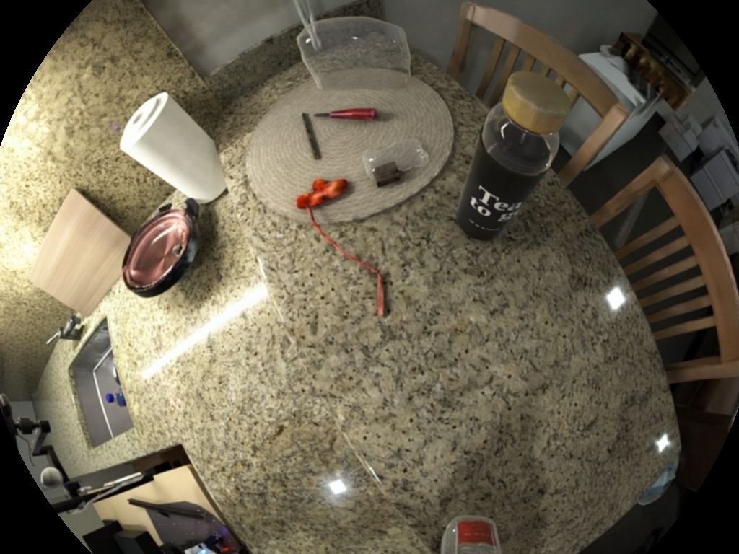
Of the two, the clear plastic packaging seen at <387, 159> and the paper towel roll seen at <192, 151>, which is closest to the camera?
The clear plastic packaging is the nearer one.

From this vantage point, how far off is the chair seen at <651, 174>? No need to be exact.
Somewhere near 27 centimeters.

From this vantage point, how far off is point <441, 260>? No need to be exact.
About 35 centimeters from the camera.

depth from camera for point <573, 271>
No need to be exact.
I'd say 31 centimeters.

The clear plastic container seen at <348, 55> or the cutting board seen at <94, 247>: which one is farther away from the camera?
That's the cutting board.

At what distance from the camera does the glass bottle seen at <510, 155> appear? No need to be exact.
Around 17 centimeters.

